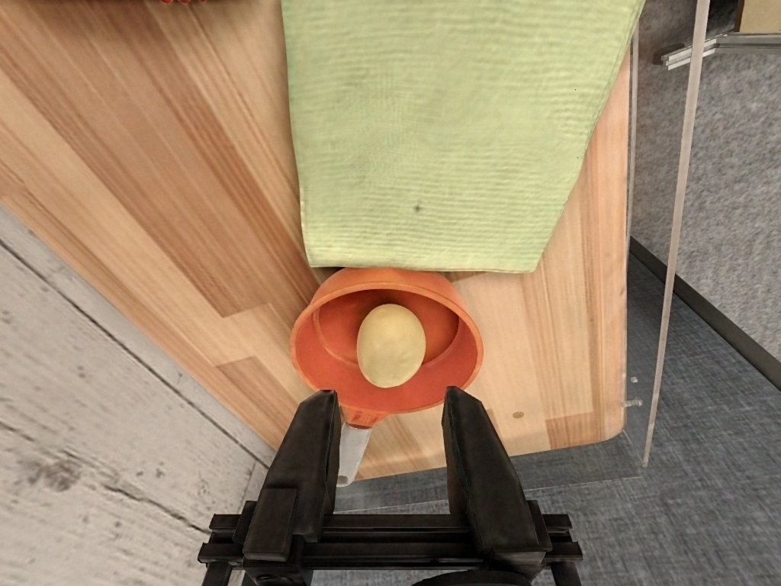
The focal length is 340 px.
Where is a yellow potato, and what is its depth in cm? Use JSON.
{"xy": [380, 338], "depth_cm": 14.0}
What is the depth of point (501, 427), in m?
0.232
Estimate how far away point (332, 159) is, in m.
0.113
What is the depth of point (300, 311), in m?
0.174
